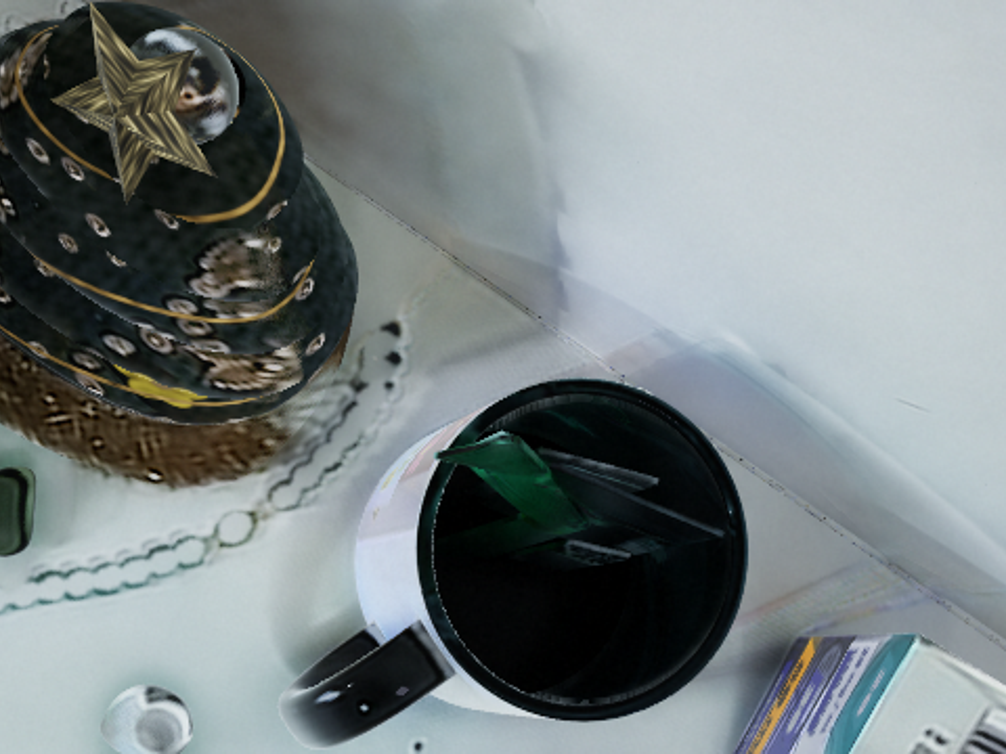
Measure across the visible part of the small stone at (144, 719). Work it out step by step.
Real size ≈ 2.4 cm
Endpoints: (102, 719), (192, 719)
Size in the image = 192 − 102 = 90 px
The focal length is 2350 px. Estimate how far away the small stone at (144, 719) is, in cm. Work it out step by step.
Depth = focal length × real size / size in the image = 2350 × 2.4 / 90 = 62.7 cm
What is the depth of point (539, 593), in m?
0.653
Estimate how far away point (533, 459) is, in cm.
55.4
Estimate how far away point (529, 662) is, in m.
0.650
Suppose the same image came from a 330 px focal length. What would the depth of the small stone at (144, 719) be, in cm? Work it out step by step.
Depth = focal length × real size / size in the image = 330 × 2.4 / 90 = 8.8 cm
